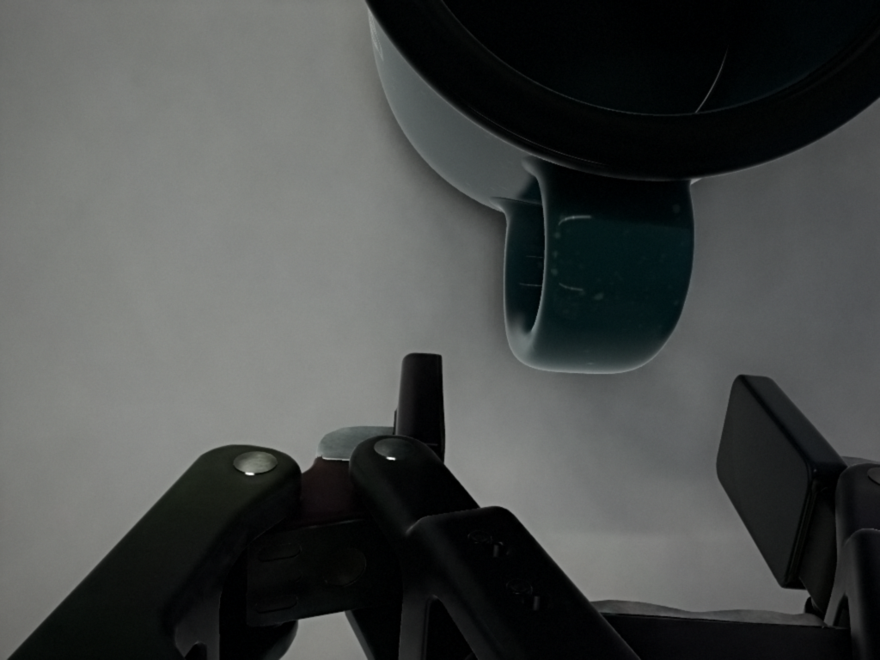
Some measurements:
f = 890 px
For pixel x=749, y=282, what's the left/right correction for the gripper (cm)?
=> 5.4 cm to the right
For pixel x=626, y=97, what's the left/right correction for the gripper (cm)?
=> 1.9 cm to the right
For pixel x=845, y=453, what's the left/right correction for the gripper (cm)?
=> 7.9 cm to the right
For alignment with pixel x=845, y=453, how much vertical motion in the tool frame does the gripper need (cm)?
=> 3.7 cm down
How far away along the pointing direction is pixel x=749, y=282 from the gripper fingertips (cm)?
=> about 6.4 cm
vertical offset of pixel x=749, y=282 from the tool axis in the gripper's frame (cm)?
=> 0.5 cm up
